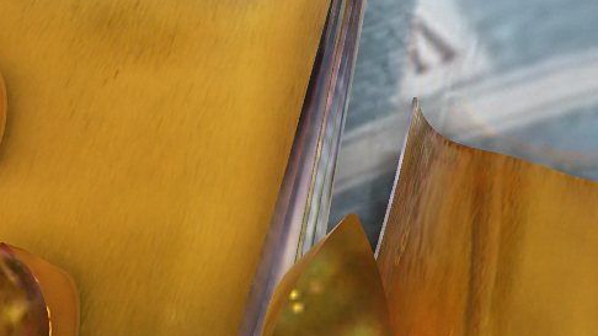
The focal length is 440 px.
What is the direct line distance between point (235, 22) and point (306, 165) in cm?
Approximately 8.4 centimeters.
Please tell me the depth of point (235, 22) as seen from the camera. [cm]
Roughly 18.0 centimeters.
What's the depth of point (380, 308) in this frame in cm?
Somewhere near 7.3 centimeters.
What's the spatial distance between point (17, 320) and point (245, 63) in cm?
11.6 centimeters or so.
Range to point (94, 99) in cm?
Close to 18.1 centimeters.
